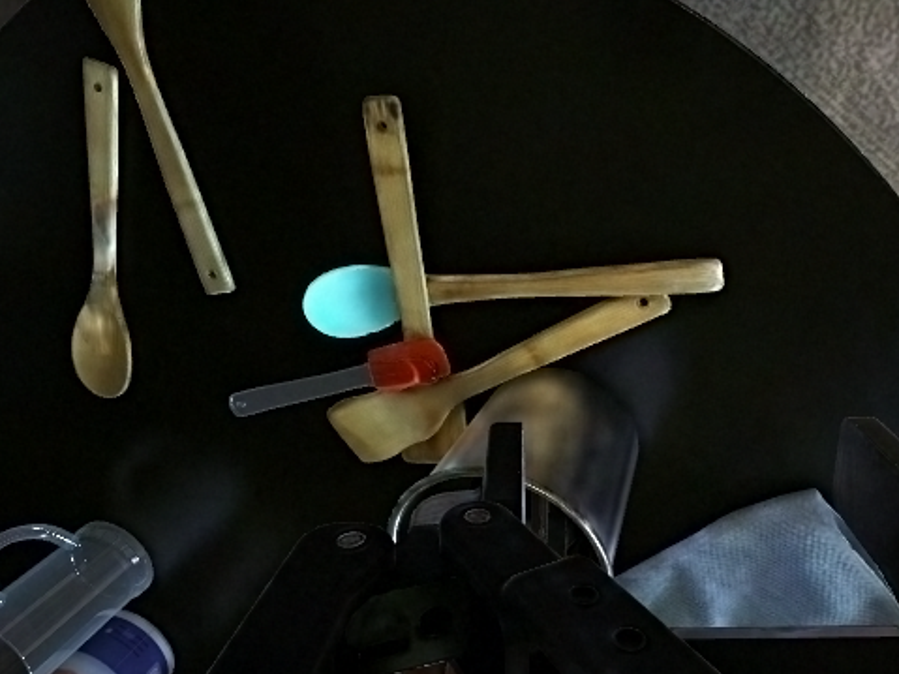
How far apart sideways are the gripper tips and the wooden utensil at 426,410, and in what direction (inches)? A rough figure will do.
5 to the left
Could you tell me how far to the left or right the spoon at 710,280 is from the fingers (inches)? A rough figure will do.
3 to the right
Say whether the utensil at 425,359 is less than 22 in from the pincer tips. (yes/no)
yes
How far should I advance the hand so its fingertips are level with the wooden utensil at 426,410 (inches)? A rough figure will do. Leave out the unit.
16
In the left-right direction, how far is pixel 355,241 from the fingers (inches)? A rough figure will do.
7 to the left
how much further forward from the jaw tips to the spoon at 710,280
Report lengths in inches. A rough figure will do. Leave out the unit.
12
How far to go forward till I'm level with pixel 654,462 (inches)? A rough figure will do. Leave out the unit.
14
